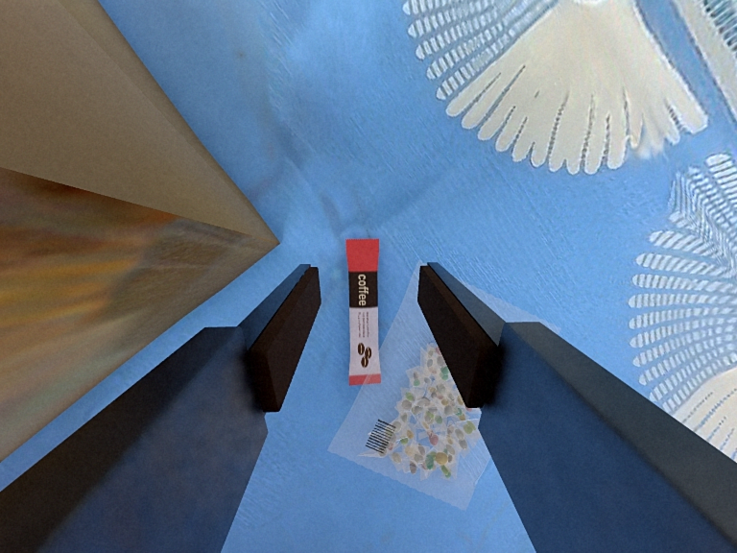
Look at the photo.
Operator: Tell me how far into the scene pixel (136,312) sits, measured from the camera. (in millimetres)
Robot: Approx. 96 millimetres.
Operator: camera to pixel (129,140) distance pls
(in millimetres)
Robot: Approx. 68 millimetres.
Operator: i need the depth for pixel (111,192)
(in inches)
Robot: Approx. 1.9 inches.
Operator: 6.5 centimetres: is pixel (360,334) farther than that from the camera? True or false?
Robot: True.
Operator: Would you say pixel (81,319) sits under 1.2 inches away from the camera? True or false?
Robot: False.
